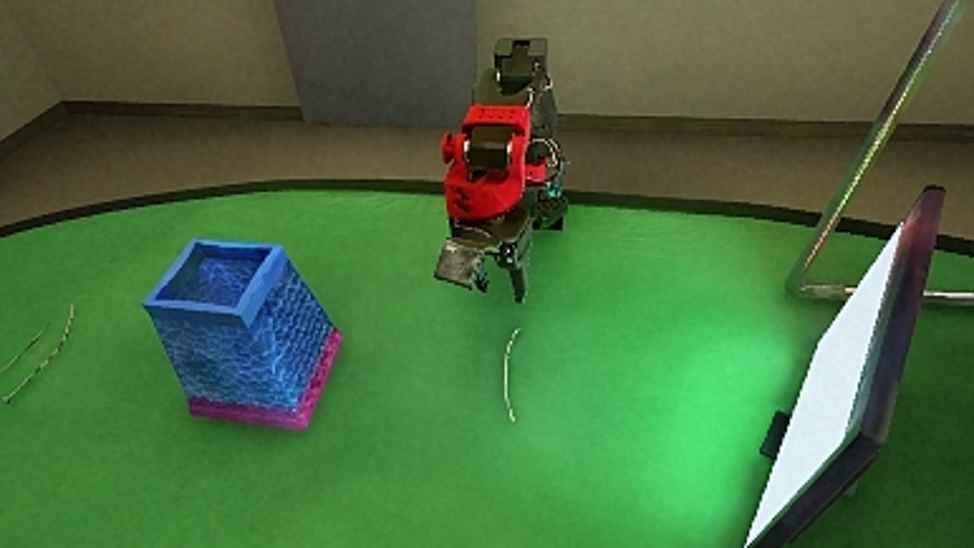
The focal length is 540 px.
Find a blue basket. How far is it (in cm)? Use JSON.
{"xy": [235, 329], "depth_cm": 45.6}
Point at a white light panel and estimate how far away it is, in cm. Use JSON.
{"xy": [844, 450], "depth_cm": 28.9}
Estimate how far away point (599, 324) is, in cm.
60.4
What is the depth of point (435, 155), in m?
2.33
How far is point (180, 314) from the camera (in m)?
0.45
